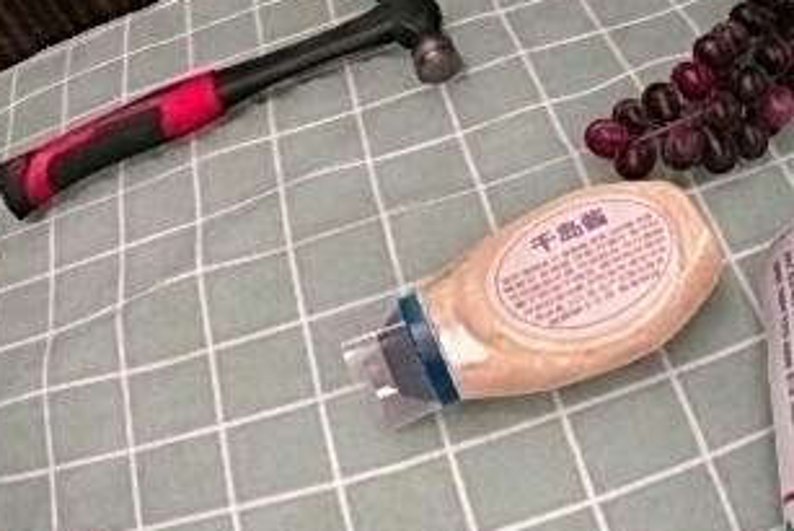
- I need the length of the beige sauce bottle at [629, 275]. Use millimeters.
- 121mm
- distance camera the beige sauce bottle at [629, 275]
Use millimeters.
- 270mm
- the depth at the dark red grapes, in millimeters?
- 351mm
